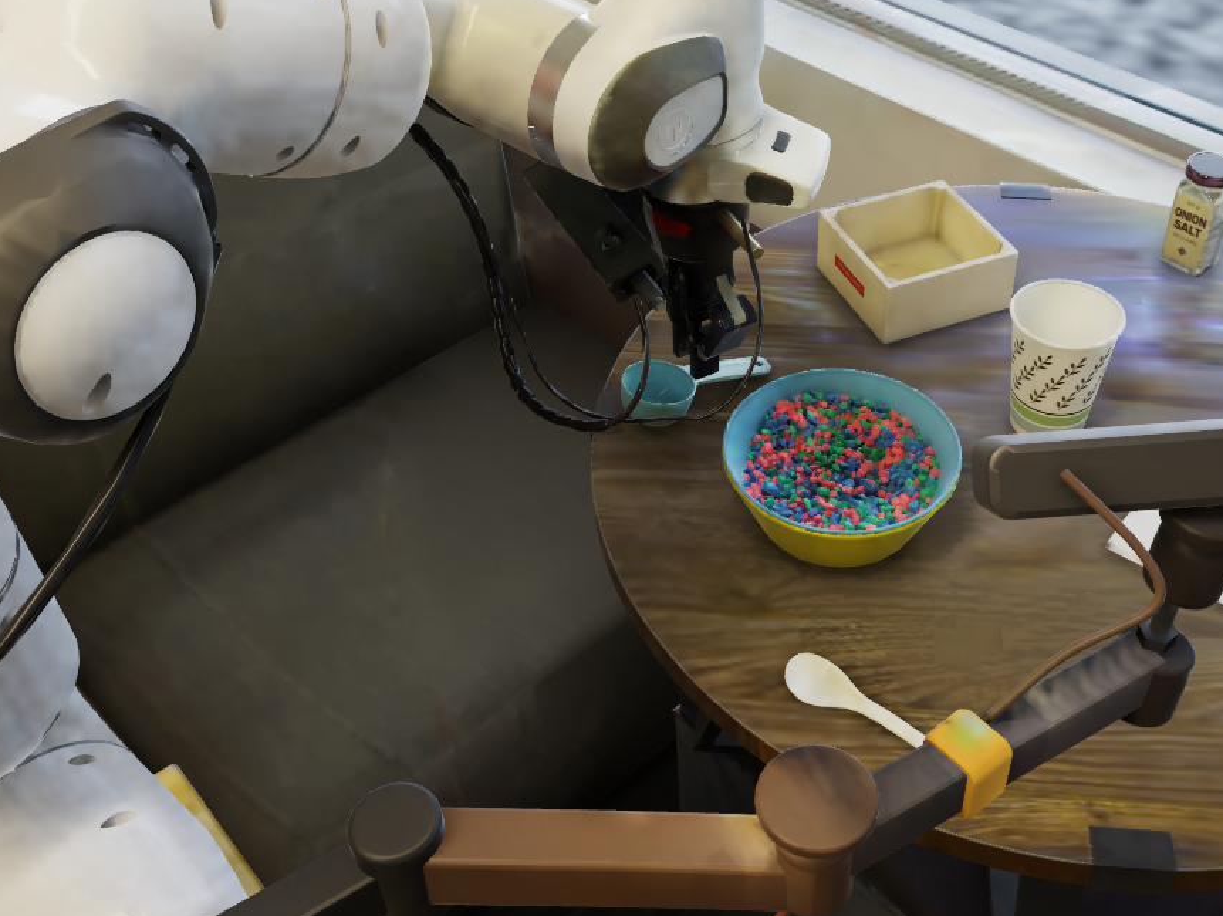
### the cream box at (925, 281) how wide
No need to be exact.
16cm

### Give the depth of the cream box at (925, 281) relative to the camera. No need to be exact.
122cm

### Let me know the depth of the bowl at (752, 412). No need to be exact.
108cm

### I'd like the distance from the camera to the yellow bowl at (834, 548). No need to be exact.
100cm

